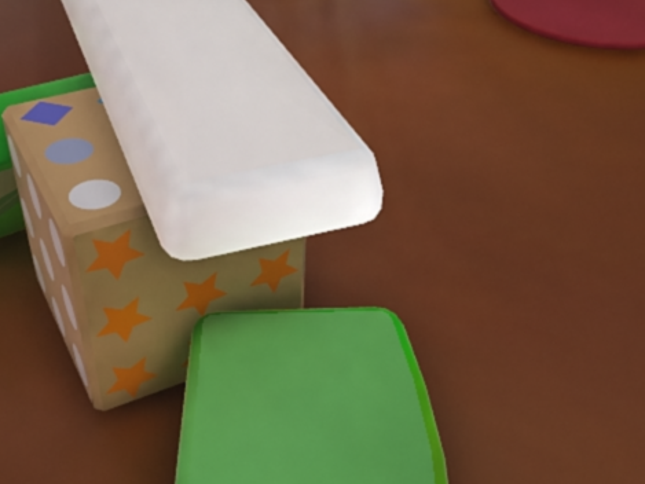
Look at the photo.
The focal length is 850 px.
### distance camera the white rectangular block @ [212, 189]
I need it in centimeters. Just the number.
14.7

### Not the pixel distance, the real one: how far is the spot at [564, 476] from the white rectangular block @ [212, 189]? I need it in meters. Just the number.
0.098

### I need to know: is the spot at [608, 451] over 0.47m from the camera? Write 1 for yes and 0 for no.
0

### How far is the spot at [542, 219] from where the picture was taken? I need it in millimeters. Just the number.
254

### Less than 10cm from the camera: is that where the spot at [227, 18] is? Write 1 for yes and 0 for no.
0

